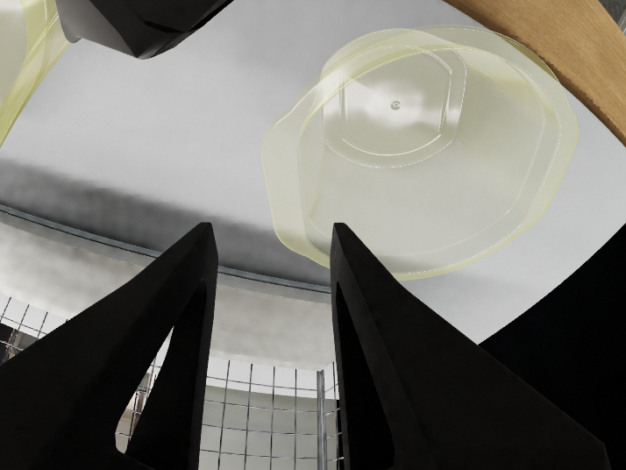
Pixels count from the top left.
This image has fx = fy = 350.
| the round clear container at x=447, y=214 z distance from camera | 0.150 metres |
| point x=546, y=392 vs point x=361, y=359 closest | point x=361, y=359 |
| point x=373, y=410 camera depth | 0.070 metres |
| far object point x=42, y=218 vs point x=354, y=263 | point x=42, y=218 |
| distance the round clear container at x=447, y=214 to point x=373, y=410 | 0.105 metres |
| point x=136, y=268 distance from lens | 0.205 metres |
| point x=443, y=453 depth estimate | 0.026 metres |
